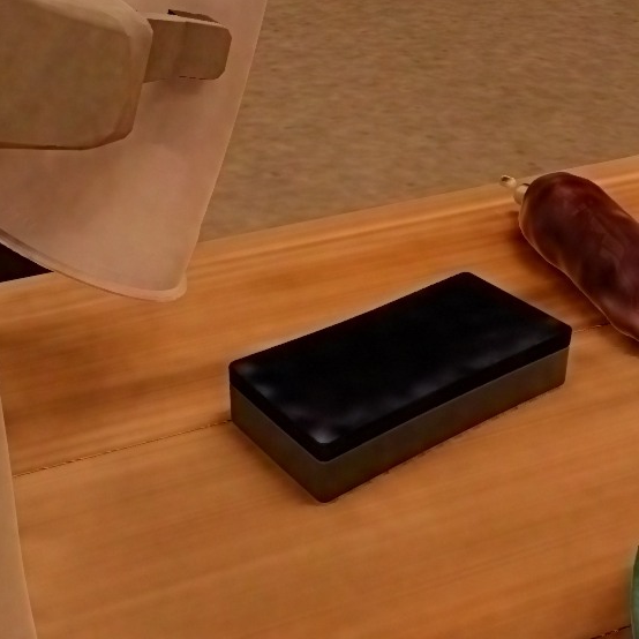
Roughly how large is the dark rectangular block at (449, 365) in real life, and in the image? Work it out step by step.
Real span ≈ 13.4 cm
Edge pixels: (253, 441), (563, 321)
Apparent span = √((563 − 253)² + (441 − 321)²) = 332 px
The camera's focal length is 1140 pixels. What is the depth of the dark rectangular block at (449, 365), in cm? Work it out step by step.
Depth = focal length × real span ÷ apparent span = 1140 × 13.4 ÷ 332 = 46.0 cm
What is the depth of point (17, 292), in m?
0.543
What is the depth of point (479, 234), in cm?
58.5
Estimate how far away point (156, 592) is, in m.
0.369
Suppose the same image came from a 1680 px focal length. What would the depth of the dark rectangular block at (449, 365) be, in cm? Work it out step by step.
Depth = focal length × real span ÷ apparent span = 1680 × 13.4 ÷ 332 = 67.8 cm
